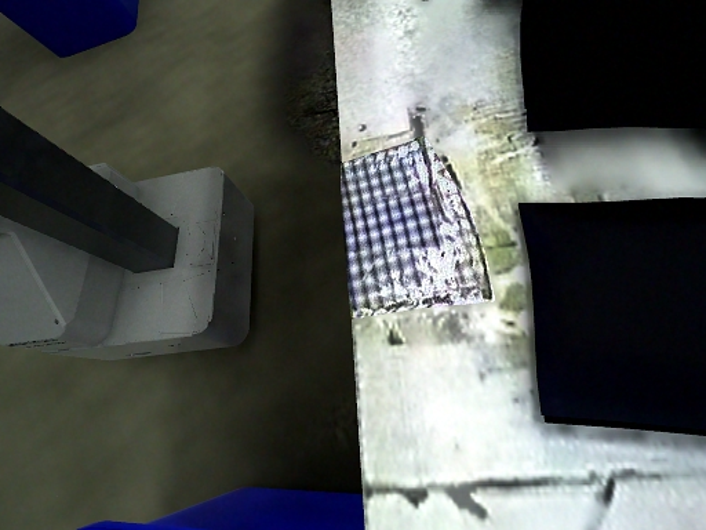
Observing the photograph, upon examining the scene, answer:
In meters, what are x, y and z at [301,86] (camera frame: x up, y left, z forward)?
(0.758, 0.220, 1.384)

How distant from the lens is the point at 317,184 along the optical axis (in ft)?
3.874

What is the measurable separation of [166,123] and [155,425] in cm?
124.0

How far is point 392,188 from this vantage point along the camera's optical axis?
21.9 cm

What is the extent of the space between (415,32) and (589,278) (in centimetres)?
23.8

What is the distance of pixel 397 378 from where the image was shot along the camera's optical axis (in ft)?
0.583

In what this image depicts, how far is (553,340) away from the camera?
0.161m

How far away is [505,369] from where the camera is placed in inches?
6.68

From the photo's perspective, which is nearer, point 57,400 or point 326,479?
point 326,479

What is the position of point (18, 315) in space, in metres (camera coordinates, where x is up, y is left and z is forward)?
(-0.112, 0.741, 0.722)

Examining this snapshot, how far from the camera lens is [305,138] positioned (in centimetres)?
127.2

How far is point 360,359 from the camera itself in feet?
0.607

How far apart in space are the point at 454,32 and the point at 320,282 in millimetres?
832

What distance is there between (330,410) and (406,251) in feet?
2.655

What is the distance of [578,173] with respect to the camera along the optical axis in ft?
0.660

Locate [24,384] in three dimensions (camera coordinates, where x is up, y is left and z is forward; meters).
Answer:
(-0.405, 1.117, 1.107)

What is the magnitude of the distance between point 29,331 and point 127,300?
0.190 metres

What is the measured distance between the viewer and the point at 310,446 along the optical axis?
870mm

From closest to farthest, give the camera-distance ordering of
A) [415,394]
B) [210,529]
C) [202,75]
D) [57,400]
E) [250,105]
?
[415,394]
[210,529]
[57,400]
[250,105]
[202,75]

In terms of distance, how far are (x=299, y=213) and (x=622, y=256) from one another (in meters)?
1.048

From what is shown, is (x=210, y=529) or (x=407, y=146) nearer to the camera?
(x=407, y=146)

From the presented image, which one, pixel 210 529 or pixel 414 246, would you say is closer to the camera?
pixel 414 246

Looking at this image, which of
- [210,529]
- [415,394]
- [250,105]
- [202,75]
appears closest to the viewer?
[415,394]
